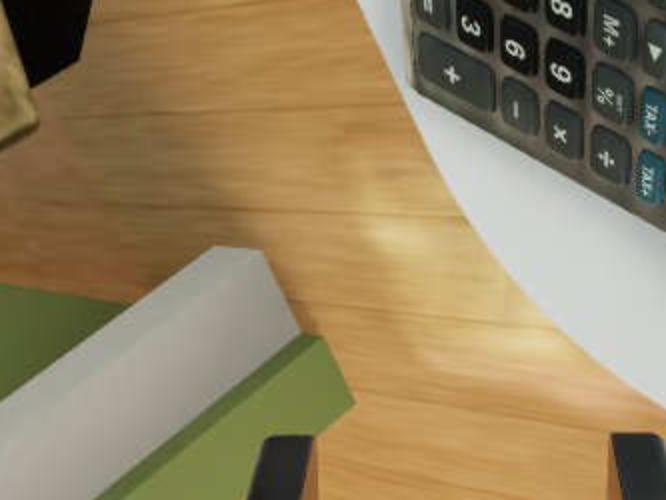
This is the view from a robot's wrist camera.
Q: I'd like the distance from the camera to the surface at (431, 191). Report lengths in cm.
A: 181.6
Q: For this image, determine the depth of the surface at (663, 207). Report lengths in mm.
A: 375
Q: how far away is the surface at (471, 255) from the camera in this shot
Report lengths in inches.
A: 72.0
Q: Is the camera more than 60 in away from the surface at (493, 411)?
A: yes
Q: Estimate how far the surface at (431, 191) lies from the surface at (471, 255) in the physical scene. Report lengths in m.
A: 0.085
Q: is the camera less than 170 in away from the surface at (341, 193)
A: yes
